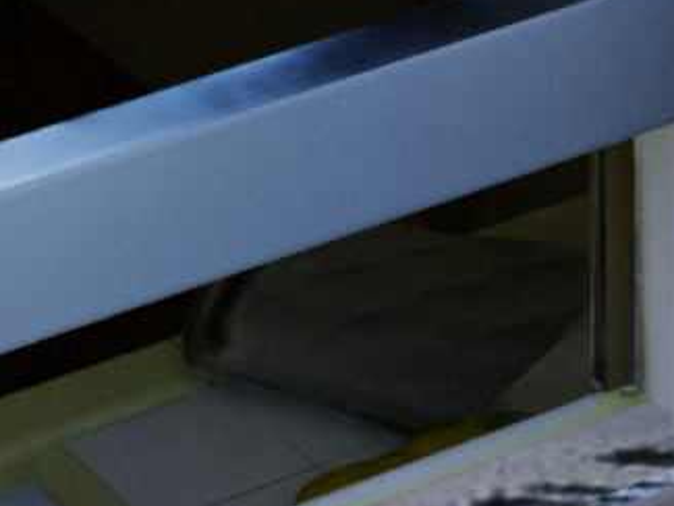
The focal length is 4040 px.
What distance separates pixel <260, 285> from the camera? (Unit: centimetres) A rough figure will do. Answer: 244
Tell me if pixel <378, 428> is nearer to the camera than 99 cm. Reply YES or NO. Answer: NO
Pixel <260, 285> to pixel <409, 307>, how far? (Unit: centimetres) A rough figure will do. Answer: 9
